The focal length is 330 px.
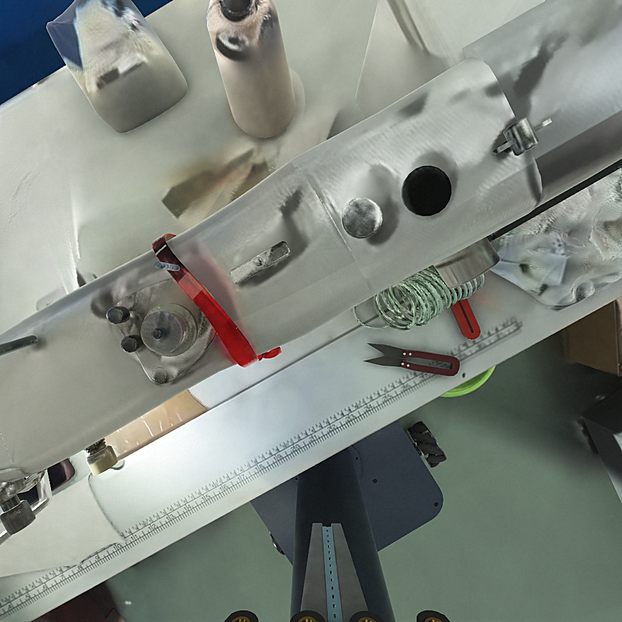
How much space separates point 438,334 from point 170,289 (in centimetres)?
31.8

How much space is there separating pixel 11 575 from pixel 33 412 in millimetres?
422

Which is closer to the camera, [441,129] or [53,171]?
[441,129]

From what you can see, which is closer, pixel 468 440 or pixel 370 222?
pixel 370 222

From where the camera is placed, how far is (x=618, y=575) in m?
1.243

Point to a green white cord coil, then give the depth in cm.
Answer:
(415, 283), 31.3 cm

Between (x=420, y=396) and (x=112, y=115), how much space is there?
18.13 inches

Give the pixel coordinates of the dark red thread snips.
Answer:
(387, 350)

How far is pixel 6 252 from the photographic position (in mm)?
385

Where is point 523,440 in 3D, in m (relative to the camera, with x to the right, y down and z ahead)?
(0.775, 0.470, 1.206)

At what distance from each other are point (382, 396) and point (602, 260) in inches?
10.65

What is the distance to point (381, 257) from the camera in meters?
0.178

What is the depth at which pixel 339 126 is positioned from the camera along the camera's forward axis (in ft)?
1.241

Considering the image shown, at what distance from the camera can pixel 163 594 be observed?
123.6cm

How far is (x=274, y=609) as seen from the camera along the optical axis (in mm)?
1243

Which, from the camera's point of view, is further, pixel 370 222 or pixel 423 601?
pixel 423 601

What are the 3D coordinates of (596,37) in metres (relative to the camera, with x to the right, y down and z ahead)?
(0.145, -0.139, 0.169)

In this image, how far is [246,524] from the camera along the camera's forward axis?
122.0 cm

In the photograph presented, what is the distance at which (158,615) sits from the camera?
124.2 cm
